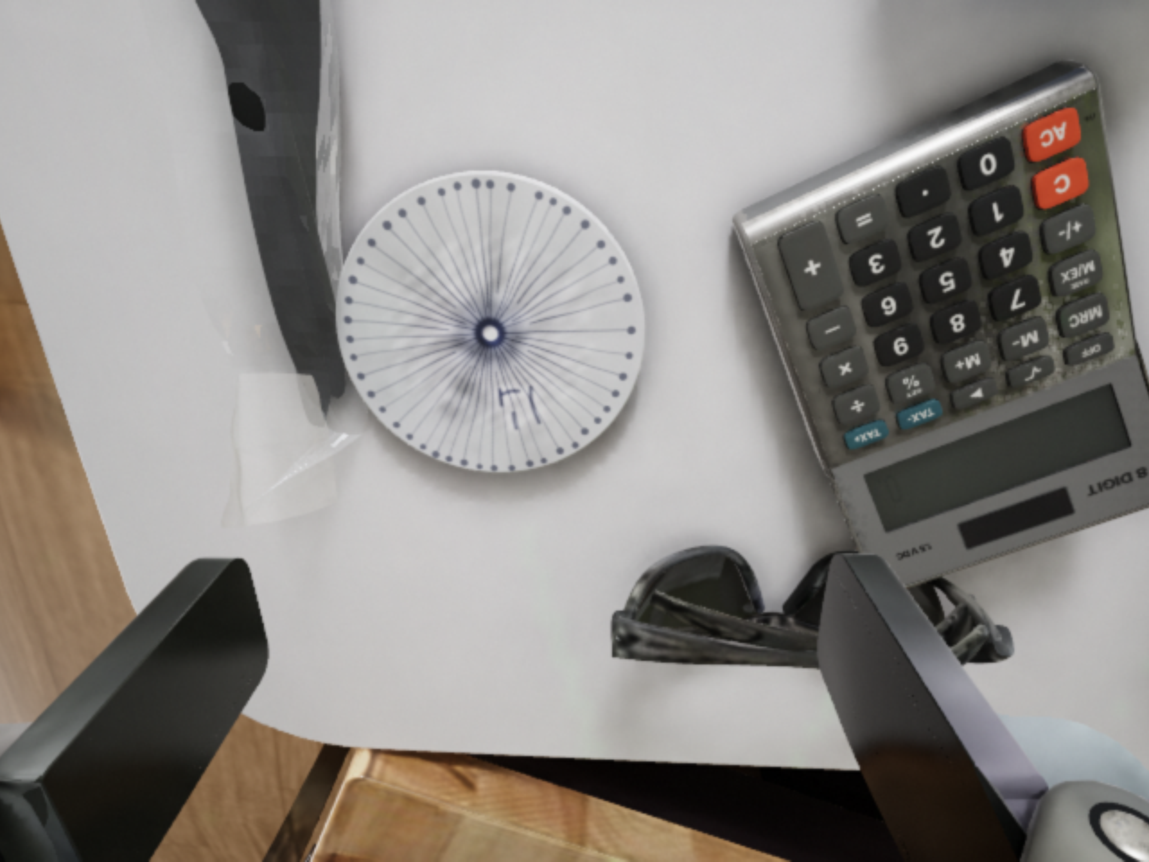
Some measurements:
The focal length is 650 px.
the white round disc grip opening (inches) ... 3.9
the dark cutlery camera distance (inches) ... 7.2
sensor-to-white round disc distance (inches) ... 8.4
